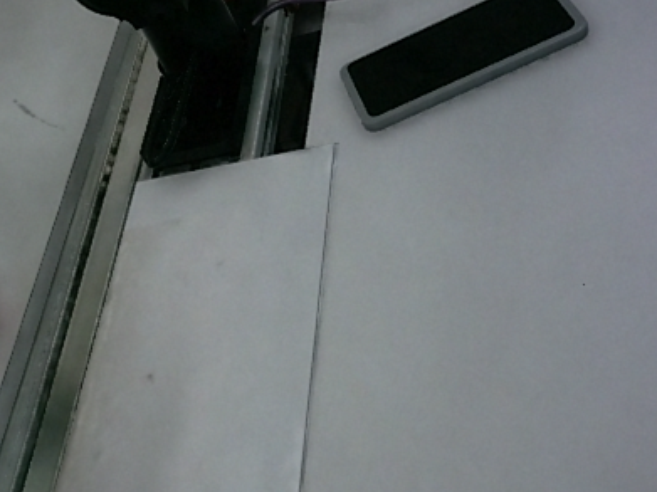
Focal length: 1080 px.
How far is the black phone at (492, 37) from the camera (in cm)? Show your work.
Physical size ≈ 15.2 cm
Opposite edges: (351, 101), (572, 2)
Size in the image = √((572 − 351)² + (101 − 2)²) = 242 px
Distance from the camera = focal length × physical size ÷ size in the image = 1080 × 15.2 ÷ 242 = 67.8 cm
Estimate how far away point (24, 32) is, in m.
0.985
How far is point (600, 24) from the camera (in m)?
0.676
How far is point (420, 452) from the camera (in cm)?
53.3
